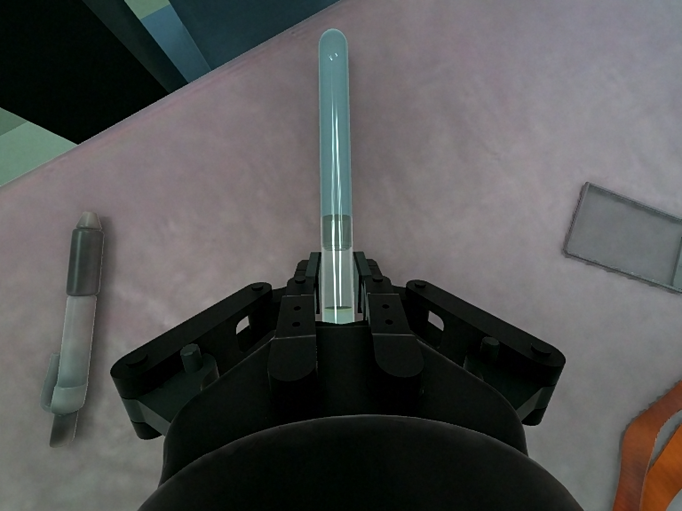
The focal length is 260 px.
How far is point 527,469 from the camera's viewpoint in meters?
0.030

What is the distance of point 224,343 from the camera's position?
3.64 inches

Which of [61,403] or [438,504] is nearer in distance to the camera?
[438,504]

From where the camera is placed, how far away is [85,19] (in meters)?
0.227

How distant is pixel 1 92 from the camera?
0.248 meters

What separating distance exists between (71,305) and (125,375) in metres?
0.142

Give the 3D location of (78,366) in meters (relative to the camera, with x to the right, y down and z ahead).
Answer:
(-0.164, 0.070, 0.160)

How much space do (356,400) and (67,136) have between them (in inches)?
18.47

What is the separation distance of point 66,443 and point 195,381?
0.563 ft

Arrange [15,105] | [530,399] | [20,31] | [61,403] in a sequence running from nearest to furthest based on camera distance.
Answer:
[530,399] → [61,403] → [20,31] → [15,105]

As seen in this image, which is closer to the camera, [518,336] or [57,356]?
[518,336]

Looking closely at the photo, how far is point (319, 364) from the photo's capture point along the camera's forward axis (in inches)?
2.88

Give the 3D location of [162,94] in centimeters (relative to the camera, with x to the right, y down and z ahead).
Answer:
(-22.8, -20.6, 32.7)

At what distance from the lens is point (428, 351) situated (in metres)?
0.078

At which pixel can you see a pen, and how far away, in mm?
[72,369], 158 mm

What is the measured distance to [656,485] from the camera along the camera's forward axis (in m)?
0.176

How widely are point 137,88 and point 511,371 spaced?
440 millimetres

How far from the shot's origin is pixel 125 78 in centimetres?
28.9

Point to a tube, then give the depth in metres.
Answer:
[330, 91], 0.157 metres
